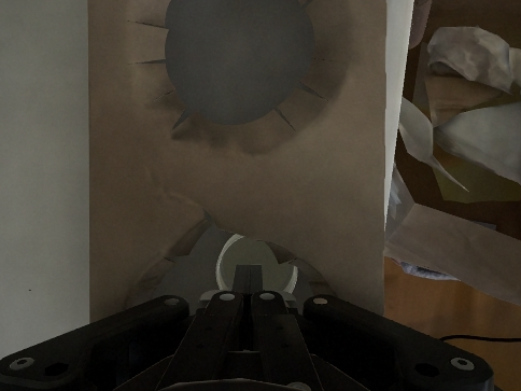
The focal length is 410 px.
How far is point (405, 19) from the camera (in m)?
0.225
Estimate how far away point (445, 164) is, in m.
0.489
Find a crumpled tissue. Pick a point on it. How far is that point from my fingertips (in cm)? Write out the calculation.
Where the fingertips would meet: pixel (249, 285), depth ≈ 19.0 cm
Crumpled tissue: pixel (473, 52), depth ≈ 42.8 cm
Forward = object depth − fingertip depth = 42.8 − 19.0 = 23.8 cm
Right of the fingertips ≈ 22.7 cm
Down from the fingertips ≈ -15.5 cm
Straight-line distance = √(forward² + right² + down²) = √(23.8² + 22.7² + (-15.5)²) = 36.4 cm
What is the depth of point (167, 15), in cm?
22.3
